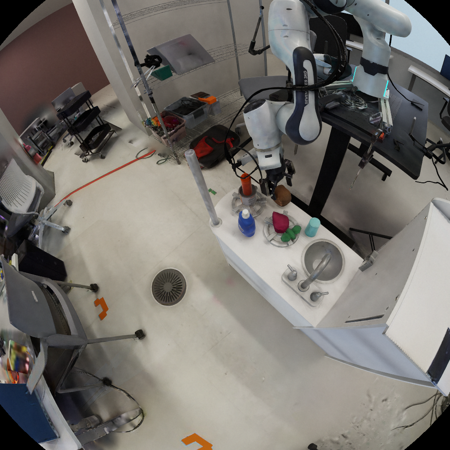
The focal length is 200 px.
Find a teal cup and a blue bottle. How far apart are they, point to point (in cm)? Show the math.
Teal cup: pixel (311, 229), depth ≈ 62.8 cm
Blue bottle: pixel (244, 228), depth ≈ 64.6 cm
Gap across the image ≈ 22.8 cm
Depth gap = 64.6 - 62.8 = 1.8 cm
Straight-line distance = √(gap across the image² + depth gap²) = √(22.8² + 1.8²) = 22.9 cm
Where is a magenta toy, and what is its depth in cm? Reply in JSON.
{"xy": [280, 221], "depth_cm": 64.2}
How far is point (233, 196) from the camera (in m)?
0.777
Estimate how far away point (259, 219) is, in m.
0.731
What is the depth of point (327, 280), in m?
0.601
